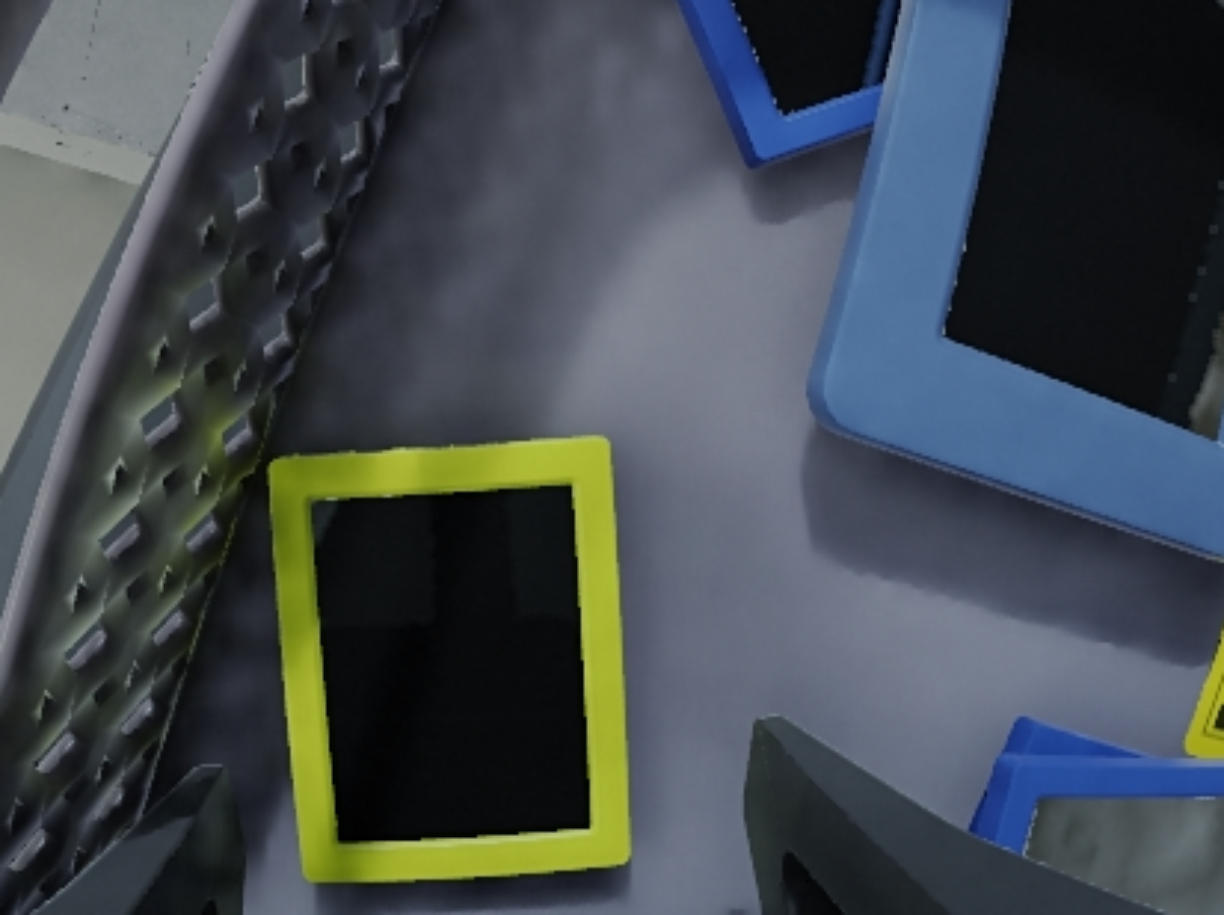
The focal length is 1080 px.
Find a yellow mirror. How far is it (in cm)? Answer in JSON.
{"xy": [407, 635], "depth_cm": 12.4}
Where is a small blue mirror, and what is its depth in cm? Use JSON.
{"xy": [813, 31], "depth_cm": 13.2}
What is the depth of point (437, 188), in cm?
13.5
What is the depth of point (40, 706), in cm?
9.4
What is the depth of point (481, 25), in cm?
13.8
